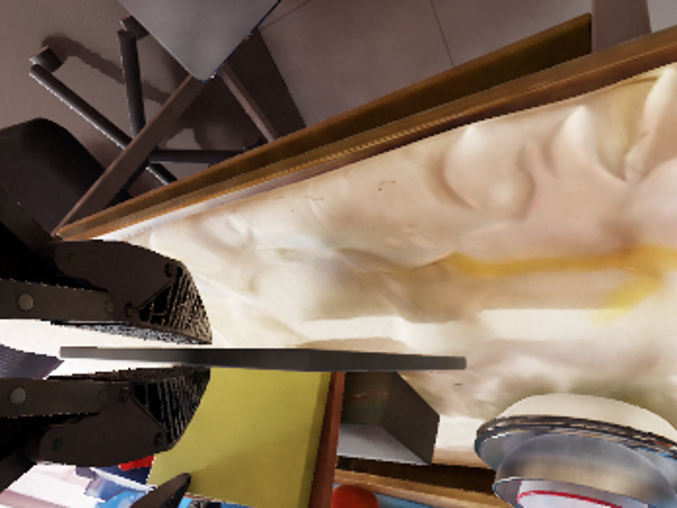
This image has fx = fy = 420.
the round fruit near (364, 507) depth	45 cm
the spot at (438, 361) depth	20 cm
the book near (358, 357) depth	15 cm
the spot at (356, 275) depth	27 cm
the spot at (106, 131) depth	121 cm
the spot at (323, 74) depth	103 cm
